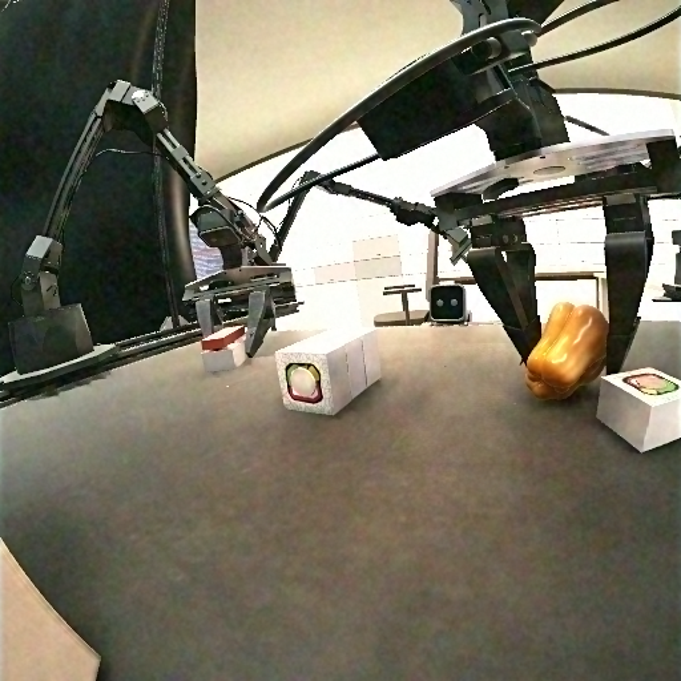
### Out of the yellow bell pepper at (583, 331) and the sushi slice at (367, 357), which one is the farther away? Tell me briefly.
the sushi slice

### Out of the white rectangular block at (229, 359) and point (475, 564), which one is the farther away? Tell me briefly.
the white rectangular block at (229, 359)

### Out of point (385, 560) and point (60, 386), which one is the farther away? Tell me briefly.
point (60, 386)

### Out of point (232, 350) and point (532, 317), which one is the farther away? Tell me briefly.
point (232, 350)

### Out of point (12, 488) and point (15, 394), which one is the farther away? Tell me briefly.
point (15, 394)

